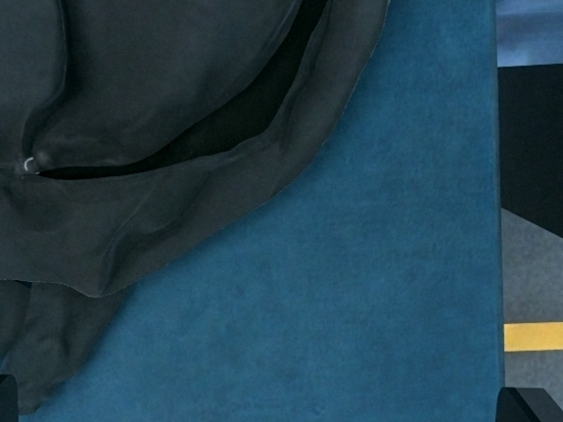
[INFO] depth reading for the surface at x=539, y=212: 71 centimeters
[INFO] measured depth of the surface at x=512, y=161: 78 centimeters
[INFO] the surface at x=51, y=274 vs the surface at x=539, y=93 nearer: the surface at x=51, y=274
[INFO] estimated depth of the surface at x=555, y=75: 68 centimeters
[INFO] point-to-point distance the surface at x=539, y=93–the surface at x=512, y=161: 9 centimeters
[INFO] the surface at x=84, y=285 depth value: 40 centimeters
